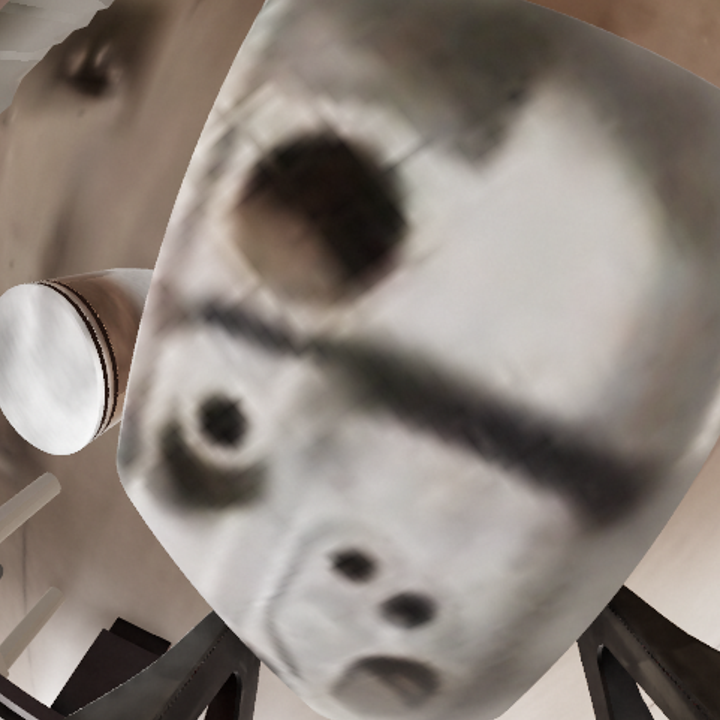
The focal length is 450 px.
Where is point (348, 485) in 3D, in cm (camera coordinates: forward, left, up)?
(6.2, 0.2, -1.8)

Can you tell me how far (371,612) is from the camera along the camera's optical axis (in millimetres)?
69

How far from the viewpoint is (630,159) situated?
0.151ft

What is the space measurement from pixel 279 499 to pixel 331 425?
15 millimetres

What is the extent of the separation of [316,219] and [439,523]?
0.04 m

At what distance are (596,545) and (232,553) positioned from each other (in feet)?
0.19

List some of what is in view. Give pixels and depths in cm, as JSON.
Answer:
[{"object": "grey metal casting", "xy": [521, 207], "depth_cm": 5.0}]

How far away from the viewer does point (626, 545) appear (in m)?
0.06

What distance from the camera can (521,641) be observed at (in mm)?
68

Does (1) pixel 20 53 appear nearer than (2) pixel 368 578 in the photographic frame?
No

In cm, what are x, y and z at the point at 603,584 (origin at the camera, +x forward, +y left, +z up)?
(6.3, -4.1, -4.0)

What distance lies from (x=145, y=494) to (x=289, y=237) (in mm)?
48

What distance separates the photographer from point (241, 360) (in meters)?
0.06

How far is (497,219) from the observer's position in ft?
0.17

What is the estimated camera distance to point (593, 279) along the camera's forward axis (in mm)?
51

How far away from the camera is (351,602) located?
69 mm

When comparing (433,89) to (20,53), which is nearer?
(433,89)
